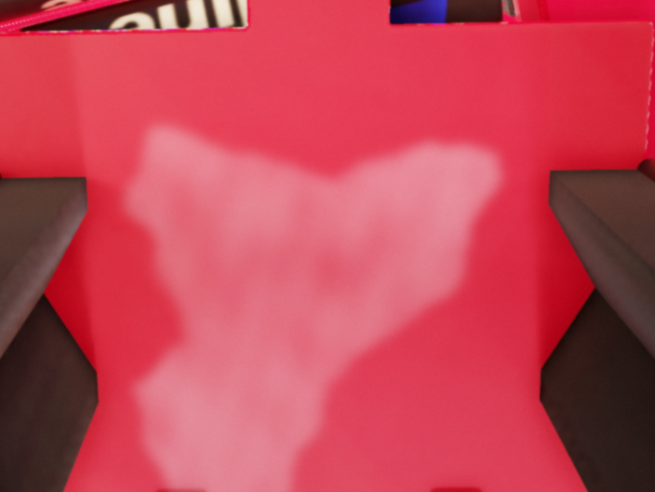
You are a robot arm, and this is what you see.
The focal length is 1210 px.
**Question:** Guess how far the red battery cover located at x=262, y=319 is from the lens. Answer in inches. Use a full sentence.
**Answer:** The red battery cover located at x=262, y=319 lies at roughly 4.3 inches from the camera.

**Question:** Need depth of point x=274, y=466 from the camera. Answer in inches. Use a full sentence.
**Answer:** The camera sees point x=274, y=466 at a depth of 4.5 inches.

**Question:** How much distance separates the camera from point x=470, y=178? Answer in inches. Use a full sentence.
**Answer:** Seen from the camera, point x=470, y=178 lies at a depth of 4.2 inches.

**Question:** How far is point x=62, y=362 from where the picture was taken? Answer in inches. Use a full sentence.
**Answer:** The distance between the lens and point x=62, y=362 is 4.1 inches.

